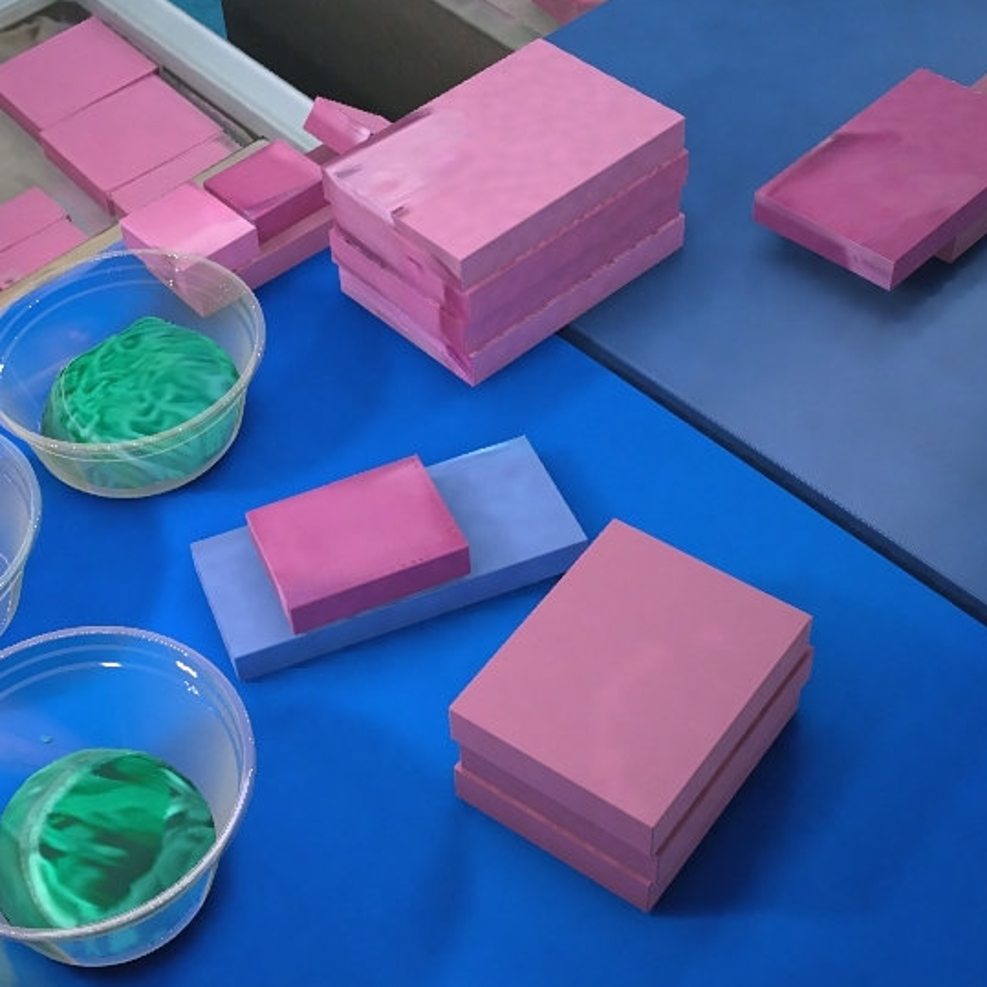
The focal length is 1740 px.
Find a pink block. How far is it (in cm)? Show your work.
Location: (418, 544)
Opposite edges: (267, 575), (448, 510)
Size in the image = √((448 - 267)² + (575 - 510)²) = 192 px
Physical size ≈ 8.4 cm
Depth = focal length · physical size / size in the image = 1740 · 8.4 / 192 = 76.1 cm
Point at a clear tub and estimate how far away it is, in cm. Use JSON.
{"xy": [90, 702], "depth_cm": 69.9}
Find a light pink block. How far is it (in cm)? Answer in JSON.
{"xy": [553, 140], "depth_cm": 85.3}
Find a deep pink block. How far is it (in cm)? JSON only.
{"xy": [898, 184], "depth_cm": 87.6}
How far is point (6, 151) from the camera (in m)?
1.35
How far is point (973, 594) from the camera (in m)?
0.75
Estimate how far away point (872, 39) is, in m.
1.02
